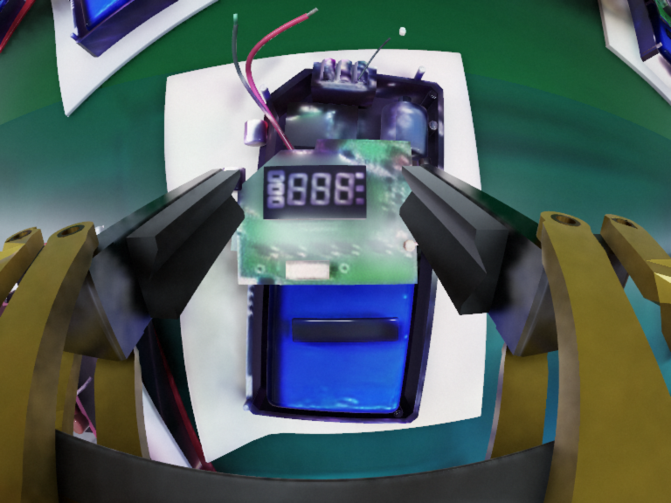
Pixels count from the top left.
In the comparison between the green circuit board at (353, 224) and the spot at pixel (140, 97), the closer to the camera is the green circuit board at (353, 224).
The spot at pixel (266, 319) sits 19cm from the camera.
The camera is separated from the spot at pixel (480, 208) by 7cm.
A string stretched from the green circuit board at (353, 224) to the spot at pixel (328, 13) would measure 17cm.
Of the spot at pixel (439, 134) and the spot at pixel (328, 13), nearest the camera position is the spot at pixel (439, 134).
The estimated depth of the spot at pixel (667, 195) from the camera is 20cm.
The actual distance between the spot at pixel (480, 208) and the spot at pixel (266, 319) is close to 15cm.
